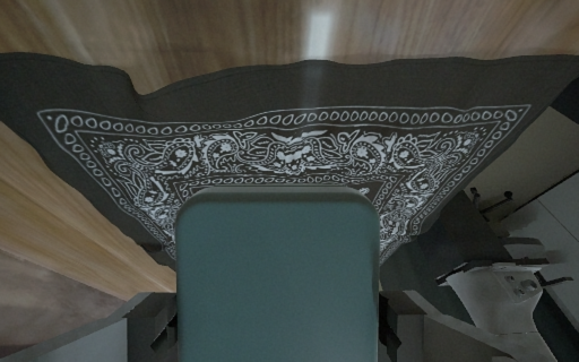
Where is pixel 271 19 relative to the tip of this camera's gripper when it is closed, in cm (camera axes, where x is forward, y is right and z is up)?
(5.9, -0.8, 15.8)

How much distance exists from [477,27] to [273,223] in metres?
0.20

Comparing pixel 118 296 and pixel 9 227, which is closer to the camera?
pixel 9 227

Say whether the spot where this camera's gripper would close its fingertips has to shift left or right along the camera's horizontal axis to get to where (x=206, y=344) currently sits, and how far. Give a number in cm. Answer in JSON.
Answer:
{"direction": "left", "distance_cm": 2.5}

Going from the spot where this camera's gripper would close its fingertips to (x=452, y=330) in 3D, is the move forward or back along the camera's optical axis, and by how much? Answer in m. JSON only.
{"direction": "back", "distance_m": 0.025}

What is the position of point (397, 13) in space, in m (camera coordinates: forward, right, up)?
(0.144, 0.072, 0.113)

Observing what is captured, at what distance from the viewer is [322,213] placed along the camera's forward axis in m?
0.07

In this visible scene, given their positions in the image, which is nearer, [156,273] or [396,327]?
[396,327]

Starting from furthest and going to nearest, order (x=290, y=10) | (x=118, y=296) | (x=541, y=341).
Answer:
(x=118, y=296), (x=541, y=341), (x=290, y=10)

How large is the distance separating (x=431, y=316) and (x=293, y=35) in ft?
0.56

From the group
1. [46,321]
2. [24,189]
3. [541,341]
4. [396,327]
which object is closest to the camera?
[396,327]

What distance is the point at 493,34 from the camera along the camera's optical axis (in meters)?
0.16

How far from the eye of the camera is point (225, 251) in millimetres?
74

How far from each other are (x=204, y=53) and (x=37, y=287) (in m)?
0.61

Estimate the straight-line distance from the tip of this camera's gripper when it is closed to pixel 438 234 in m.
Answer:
0.73

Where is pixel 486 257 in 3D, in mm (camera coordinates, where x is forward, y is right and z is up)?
(571, 526, -204)

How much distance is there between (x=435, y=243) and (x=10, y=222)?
93.5 centimetres

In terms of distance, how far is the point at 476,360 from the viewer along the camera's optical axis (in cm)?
5.5

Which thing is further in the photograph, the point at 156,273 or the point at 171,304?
the point at 156,273

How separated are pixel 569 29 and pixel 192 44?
273mm

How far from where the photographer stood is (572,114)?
13.85 inches

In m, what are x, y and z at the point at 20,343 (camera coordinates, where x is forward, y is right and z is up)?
(0.390, -0.489, -0.295)

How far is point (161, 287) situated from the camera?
594mm

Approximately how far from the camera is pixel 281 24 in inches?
5.73

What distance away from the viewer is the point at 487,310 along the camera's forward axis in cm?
52.2

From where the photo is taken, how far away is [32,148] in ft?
0.70

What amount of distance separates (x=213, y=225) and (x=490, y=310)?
743 mm
